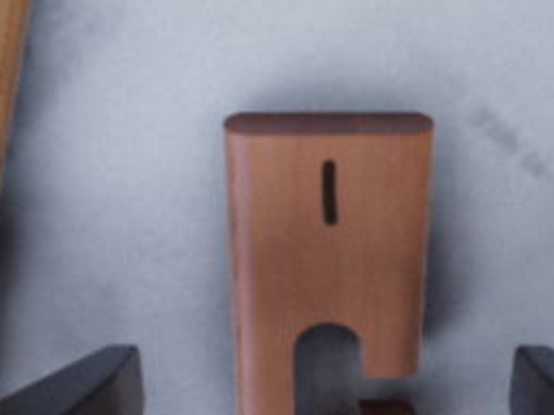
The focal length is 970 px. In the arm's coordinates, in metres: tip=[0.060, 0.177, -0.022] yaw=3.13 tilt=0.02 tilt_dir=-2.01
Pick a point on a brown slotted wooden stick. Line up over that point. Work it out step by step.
Brown slotted wooden stick: pixel (351, 251)
Spot straight below the gripper: (325, 319)
Error right in the image ≈ 0.004 m
Error up in the image ≈ 0.011 m
Image right, in the arm's axes = (cos(yaw), sin(yaw)) = (cos(3.13), sin(3.13)) = (-1.000, 0.012)
Image up, in the arm's axes = (-sin(yaw), cos(yaw)) = (-0.012, -1.000)
Move = error right × image right + error up × image up = 0.004 × (-1.000, 0.012) + 0.011 × (-0.012, -1.000) = (-0.004, -0.011) m
New position = tip + move = (0.060, 0.177) + (-0.004, -0.011) = (0.056, 0.166) m
Distance to move = √((-0.004)² + (-0.011)²) = 0.012 m
Already lined up (within 0.02 m)? 0.012 < 0.02, so yes
